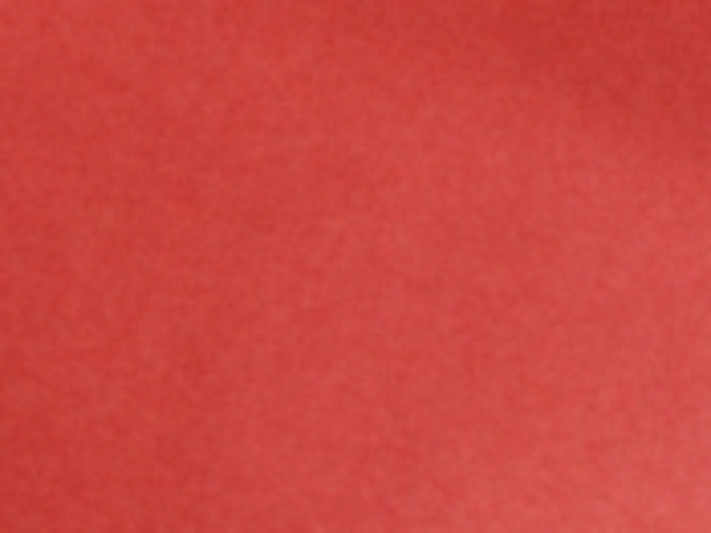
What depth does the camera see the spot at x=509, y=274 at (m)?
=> about 0.200 metres
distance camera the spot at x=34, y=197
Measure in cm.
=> about 19.7 centimetres
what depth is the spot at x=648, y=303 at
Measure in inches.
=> about 7.9 inches
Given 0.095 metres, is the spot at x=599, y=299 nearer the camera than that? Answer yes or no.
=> no
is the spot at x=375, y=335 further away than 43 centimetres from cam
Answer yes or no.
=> no
